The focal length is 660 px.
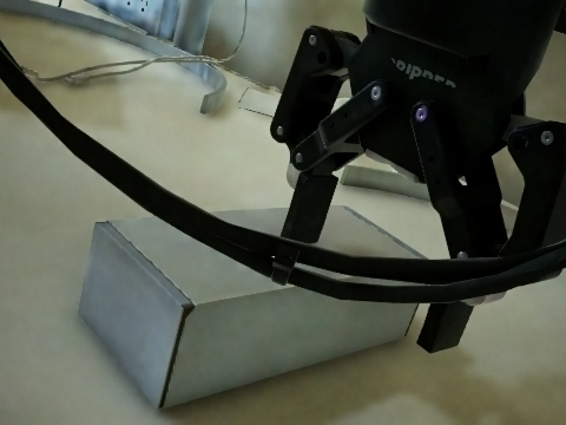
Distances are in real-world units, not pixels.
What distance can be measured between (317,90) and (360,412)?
15.6cm

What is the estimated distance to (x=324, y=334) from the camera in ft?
1.079

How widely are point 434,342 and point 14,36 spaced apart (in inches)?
28.15

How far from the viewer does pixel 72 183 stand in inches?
18.10

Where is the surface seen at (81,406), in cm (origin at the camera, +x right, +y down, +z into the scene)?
(-8.0, 7.8, 26.6)

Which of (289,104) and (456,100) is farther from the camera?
(289,104)

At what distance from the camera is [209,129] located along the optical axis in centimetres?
67.7

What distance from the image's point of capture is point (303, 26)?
93.8 centimetres

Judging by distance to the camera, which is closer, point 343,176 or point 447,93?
point 447,93

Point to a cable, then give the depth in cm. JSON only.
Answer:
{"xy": [31, 72], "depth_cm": 62.2}

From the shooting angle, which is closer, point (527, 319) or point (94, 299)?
point (94, 299)

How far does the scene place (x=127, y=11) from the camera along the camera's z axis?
3.539 ft

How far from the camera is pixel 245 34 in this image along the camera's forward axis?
1.008 metres

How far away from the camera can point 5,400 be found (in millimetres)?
258

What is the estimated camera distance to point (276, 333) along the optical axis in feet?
0.989

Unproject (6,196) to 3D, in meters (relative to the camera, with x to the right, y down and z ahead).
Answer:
(-0.171, -0.010, 0.415)

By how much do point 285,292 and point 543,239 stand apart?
115 mm

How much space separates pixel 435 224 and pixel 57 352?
0.394 meters
